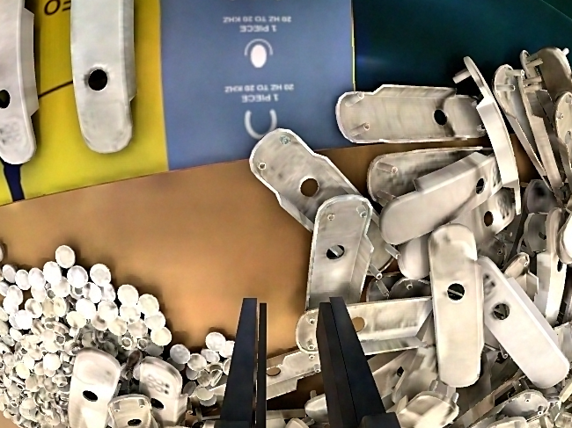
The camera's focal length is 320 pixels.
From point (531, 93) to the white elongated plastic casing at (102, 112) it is 22.3 cm.
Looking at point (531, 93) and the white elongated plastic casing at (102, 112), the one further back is point (531, 93).
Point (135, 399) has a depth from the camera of 13.0 cm.
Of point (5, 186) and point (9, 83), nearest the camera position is point (9, 83).
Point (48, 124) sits 11.2 cm from the camera.
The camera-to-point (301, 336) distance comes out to 14.4 cm.
